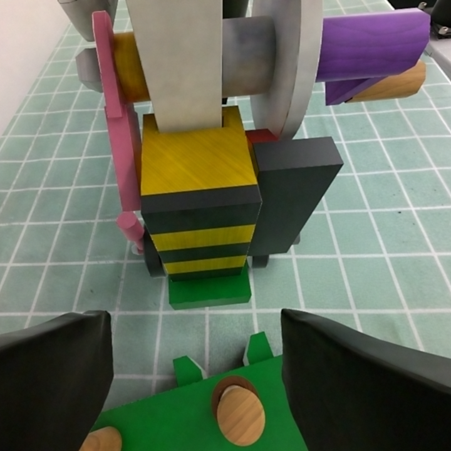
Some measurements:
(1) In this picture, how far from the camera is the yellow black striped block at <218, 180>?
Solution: 7.3 centimeters
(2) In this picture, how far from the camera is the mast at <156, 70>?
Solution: 6.7 centimeters
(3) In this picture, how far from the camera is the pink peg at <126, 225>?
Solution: 18.2 centimeters
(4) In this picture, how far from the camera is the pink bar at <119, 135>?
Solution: 8.4 centimeters
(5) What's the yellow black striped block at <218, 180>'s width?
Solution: 3.2 centimeters
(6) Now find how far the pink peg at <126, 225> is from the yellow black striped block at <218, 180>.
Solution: 12.3 centimeters
